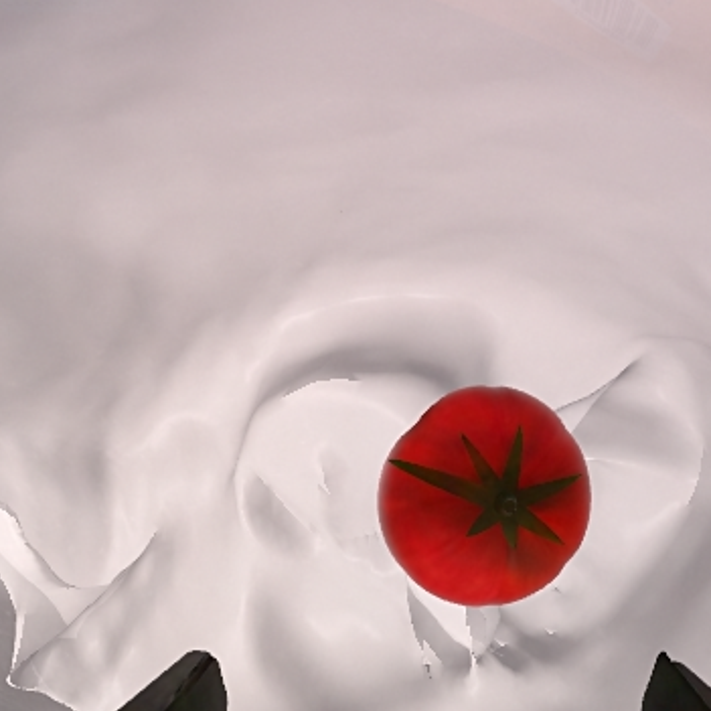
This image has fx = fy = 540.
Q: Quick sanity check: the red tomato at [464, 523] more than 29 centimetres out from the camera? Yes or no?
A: no
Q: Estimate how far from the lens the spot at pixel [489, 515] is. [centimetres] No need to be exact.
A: 16 centimetres
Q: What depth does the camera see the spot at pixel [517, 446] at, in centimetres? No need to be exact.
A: 16 centimetres
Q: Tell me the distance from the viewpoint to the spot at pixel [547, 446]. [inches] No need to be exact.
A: 7 inches
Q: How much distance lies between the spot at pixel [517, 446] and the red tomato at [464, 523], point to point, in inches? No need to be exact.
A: 1 inch
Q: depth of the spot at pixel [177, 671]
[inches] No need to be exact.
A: 3 inches
